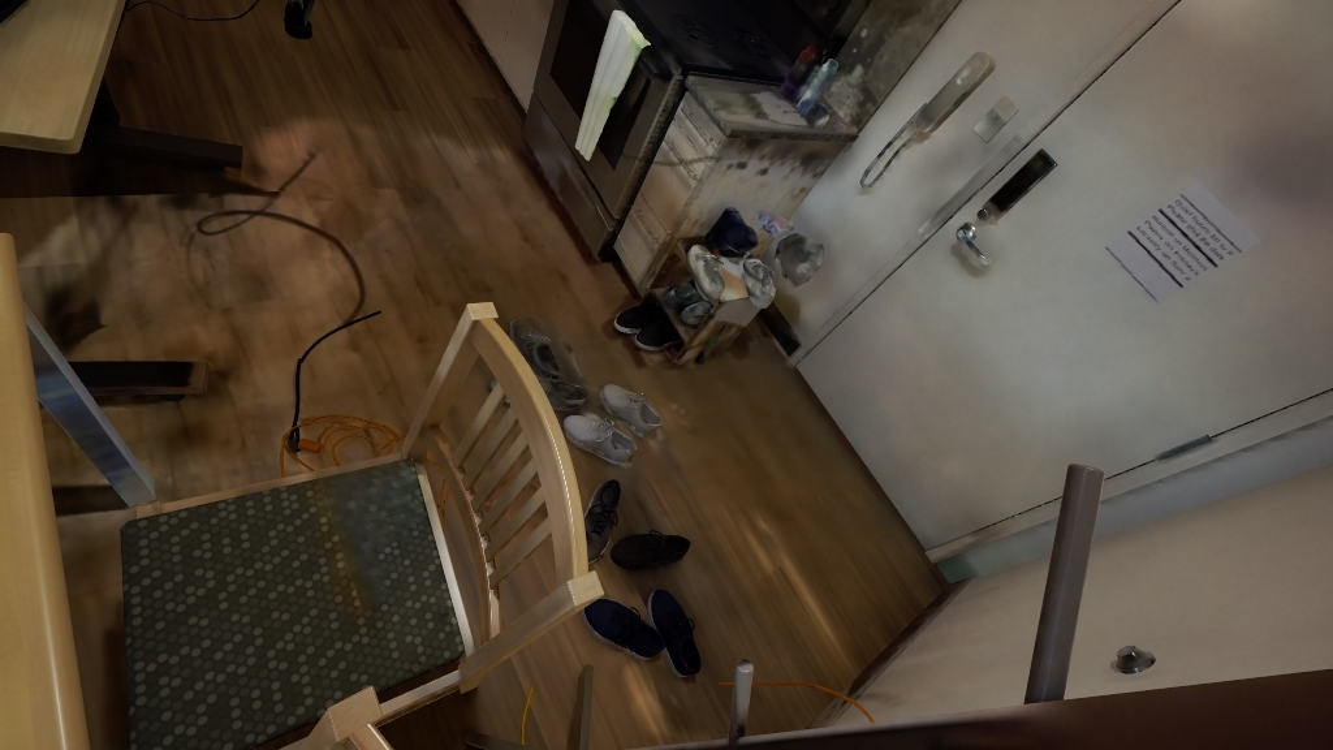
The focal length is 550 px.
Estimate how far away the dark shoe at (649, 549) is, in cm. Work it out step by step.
Actual size ≈ 25.1 cm
Opposite edges: (610, 557), (690, 541)
Size in the image = √((690 - 610)² + (557 - 541)²) = 82 px
Depth = focal length · actual size / size in the image = 550 · 25.1 / 82 = 168.4 cm
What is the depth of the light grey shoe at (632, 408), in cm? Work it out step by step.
Actual size ≈ 24.1 cm
Opposite edges: (605, 386), (658, 429)
Size in the image = √((658 - 605)² + (429 - 386)²) = 68 px
Depth = focal length · actual size / size in the image = 550 · 24.1 / 68 = 194.9 cm
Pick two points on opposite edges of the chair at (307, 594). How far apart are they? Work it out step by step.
Actual size ≈ 72.7 cm
Opposite edges: (127, 705), (564, 438)
Size in the image = √((564 - 127)² + (705 - 438)²) = 512 px
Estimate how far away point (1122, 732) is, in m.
0.302
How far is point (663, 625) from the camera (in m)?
1.516
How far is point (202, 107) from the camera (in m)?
1.893
